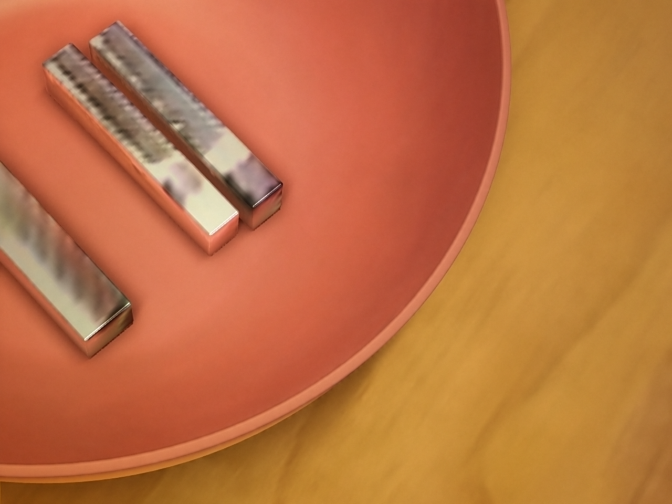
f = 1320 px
What's the physical length of the short bar seen at <198, 213>? [m] Digits only.
Answer:
0.058
What distance separates the short bar seen at <198, 213> from the camera? [m] Digits only.
Answer:
0.287
